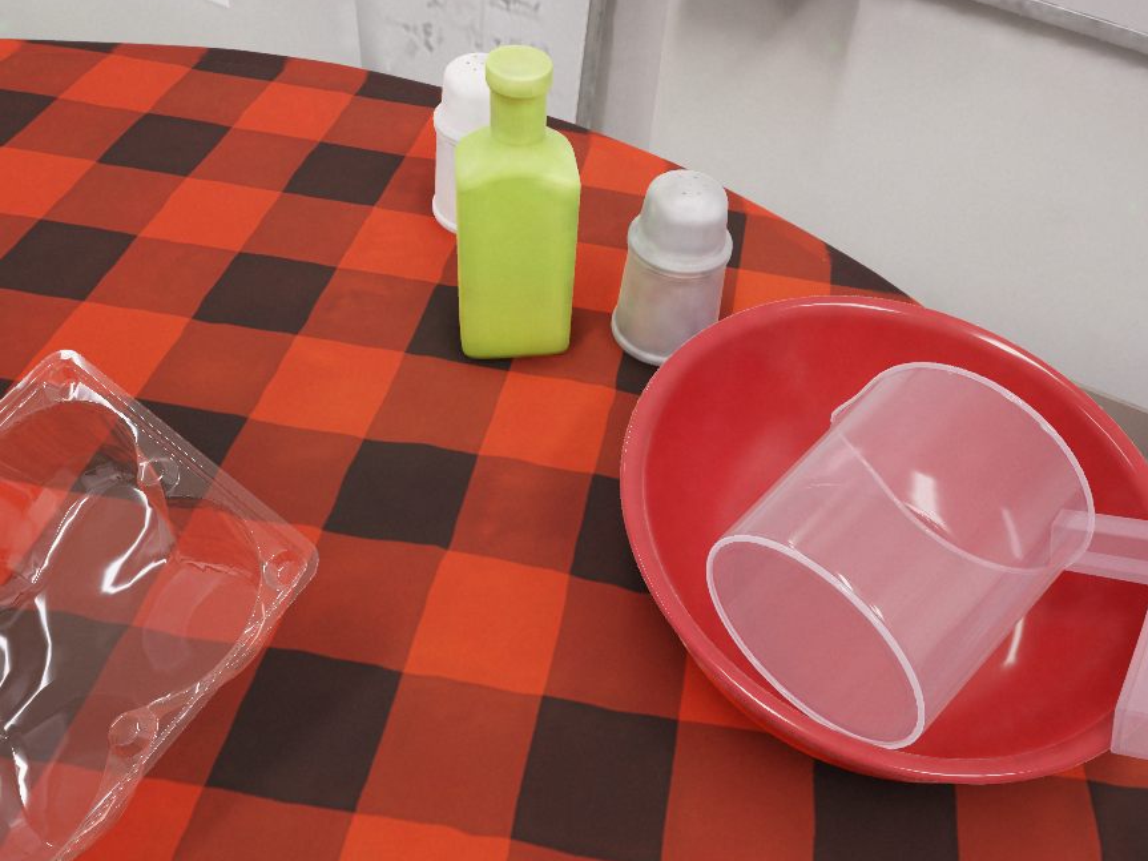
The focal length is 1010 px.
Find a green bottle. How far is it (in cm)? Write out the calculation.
Position in the image: (503, 232)
Edges: (456, 202), (579, 202)
Size in the image = 579 - 456 = 123 px
Real size: about 4.0 cm
Depth = focal length * real size / size in the image = 1010 * 4.0 / 123 = 32.8 cm
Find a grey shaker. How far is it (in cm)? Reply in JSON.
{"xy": [689, 229], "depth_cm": 35.1}
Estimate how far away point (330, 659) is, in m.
0.29
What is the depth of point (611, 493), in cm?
34.5
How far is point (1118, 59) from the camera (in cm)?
108.4
